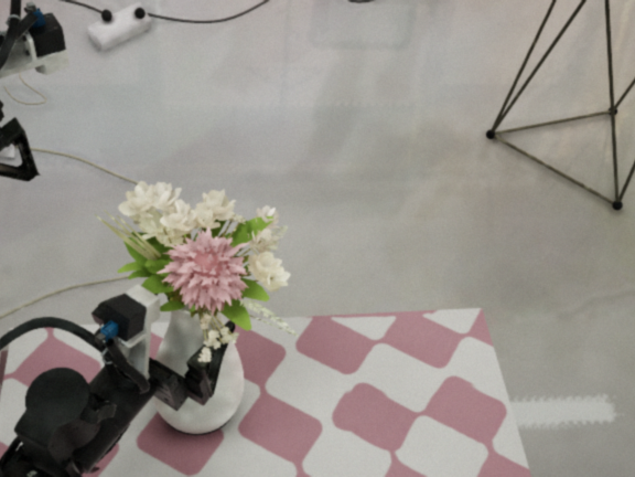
the power strip located at (101, 44) or the spot at pixel (393, 258) nearer to camera
Answer: spot at pixel (393, 258)
Is the spot at pixel (337, 449) set back farther from the camera than the spot at pixel (476, 265)?
Answer: nope
Of the spot at pixel (200, 73) and the spot at pixel (336, 364), is the latter farther from the camera?
Answer: nope
Can you measure the spot at pixel (336, 364) to the power strip located at (101, 44), in meters? A rough figure will do. Leave out the unit.
Answer: 1.9
How far would I have to move to get from the spot at pixel (476, 265) to the spot at pixel (14, 377) in a straight line, in meters? A rough figure will do. Leave out the unit.
Answer: 1.5
